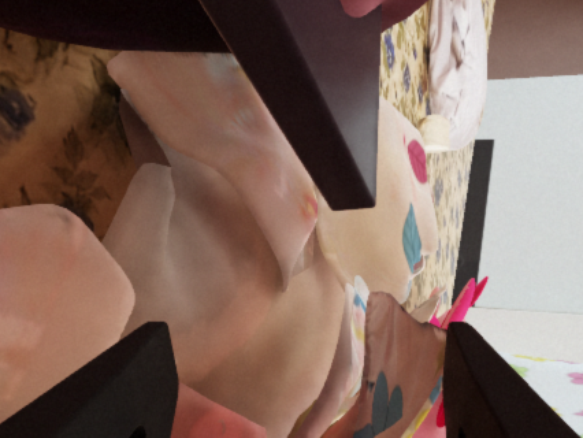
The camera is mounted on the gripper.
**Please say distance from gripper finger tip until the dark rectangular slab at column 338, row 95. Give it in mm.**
Roughly 58 millimeters

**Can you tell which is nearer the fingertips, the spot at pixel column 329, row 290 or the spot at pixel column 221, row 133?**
The spot at pixel column 221, row 133

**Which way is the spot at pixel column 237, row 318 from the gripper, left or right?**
Left

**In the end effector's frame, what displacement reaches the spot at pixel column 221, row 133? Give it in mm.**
Left: 39 millimeters; down: 19 millimeters; forward: 125 millimeters

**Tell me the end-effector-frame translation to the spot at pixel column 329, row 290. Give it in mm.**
Left: 7 millimeters; down: 124 millimeters; forward: 172 millimeters

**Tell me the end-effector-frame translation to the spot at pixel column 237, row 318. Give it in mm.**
Left: 36 millimeters; down: 80 millimeters; forward: 100 millimeters

